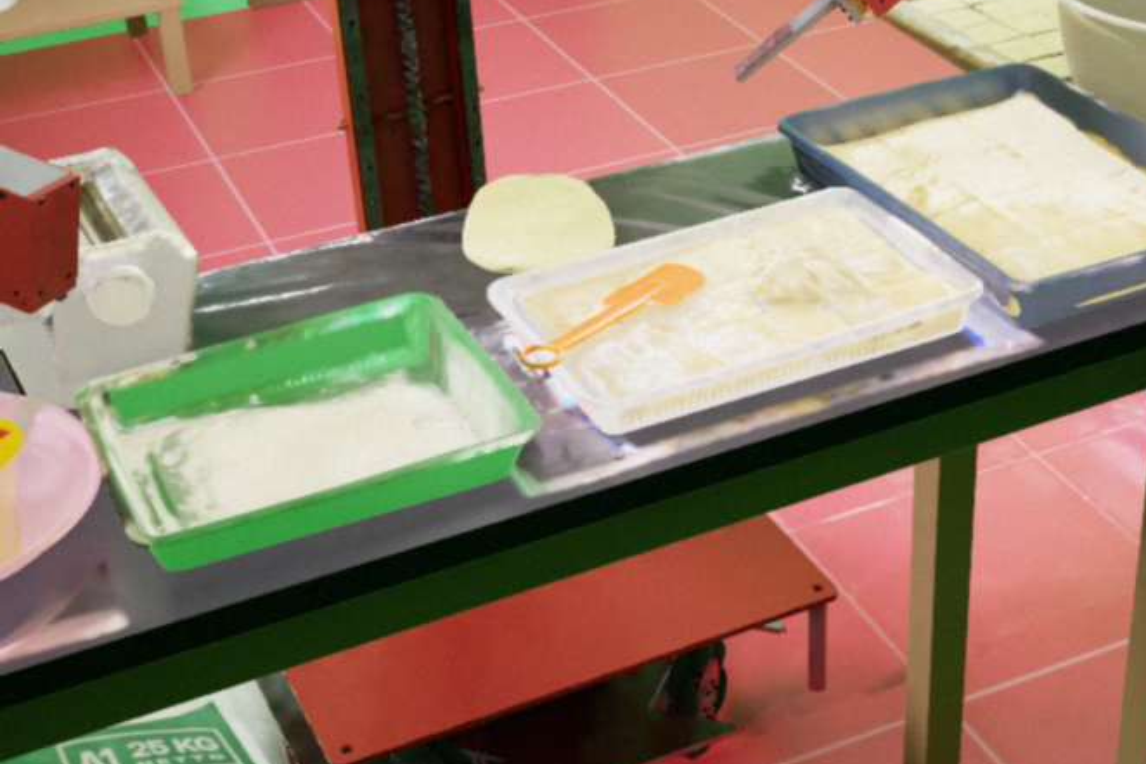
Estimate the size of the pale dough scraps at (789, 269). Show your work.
True size ≈ 8.5 cm
Edge pixels: (748, 263), (865, 281)
Apparent size = √((865 − 748)² + (281 − 263)²) = 118 px
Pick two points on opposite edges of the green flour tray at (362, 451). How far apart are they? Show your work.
True size ≈ 25.9 cm
Edge pixels: (105, 484), (503, 370)
Apparent size = √((503 − 105)² + (484 − 370)²) = 414 px
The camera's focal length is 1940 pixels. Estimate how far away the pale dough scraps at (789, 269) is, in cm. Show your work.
Distance = focal length × true size ÷ apparent size = 1940 × 8.5 ÷ 118 = 139.7 cm
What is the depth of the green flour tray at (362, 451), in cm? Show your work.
Distance = focal length × true size ÷ apparent size = 1940 × 25.9 ÷ 414 = 121.4 cm
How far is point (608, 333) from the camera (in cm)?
133.8
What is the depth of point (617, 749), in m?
2.06
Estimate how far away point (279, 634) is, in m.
1.19
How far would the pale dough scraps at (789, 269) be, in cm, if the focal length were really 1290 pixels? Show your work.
Distance = focal length × true size ÷ apparent size = 1290 × 8.5 ÷ 118 = 92.9 cm
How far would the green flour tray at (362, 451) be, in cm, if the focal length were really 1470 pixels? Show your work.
Distance = focal length × true size ÷ apparent size = 1470 × 25.9 ÷ 414 = 92.0 cm
